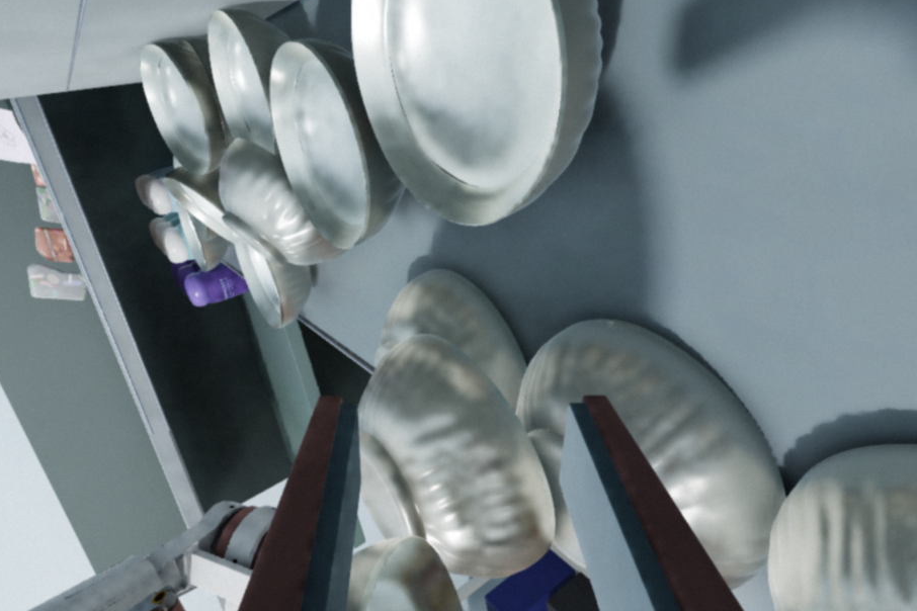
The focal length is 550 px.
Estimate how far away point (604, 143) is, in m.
0.21
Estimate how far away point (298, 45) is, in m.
0.28
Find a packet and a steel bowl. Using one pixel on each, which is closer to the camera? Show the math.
Packet: pixel (59, 282), depth ≈ 102.8 cm
Steel bowl: pixel (448, 466), depth ≈ 21.7 cm
Depths: 21.7 < 102.8
Answer: steel bowl
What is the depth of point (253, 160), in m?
0.37
